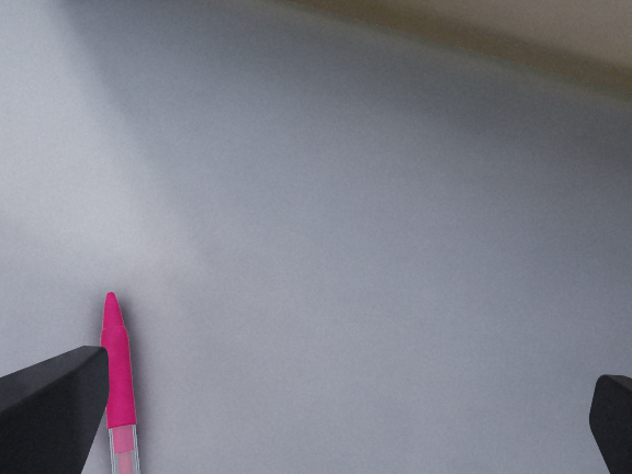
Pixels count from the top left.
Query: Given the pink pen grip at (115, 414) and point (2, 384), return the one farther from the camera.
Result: The pink pen grip at (115, 414)
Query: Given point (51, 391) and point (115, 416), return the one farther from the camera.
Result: Point (115, 416)
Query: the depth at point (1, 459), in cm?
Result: Around 7.1 cm
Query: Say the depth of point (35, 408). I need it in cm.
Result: Around 7.8 cm
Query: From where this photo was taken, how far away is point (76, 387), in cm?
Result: Around 8.9 cm
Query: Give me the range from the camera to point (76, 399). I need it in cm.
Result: Around 8.9 cm
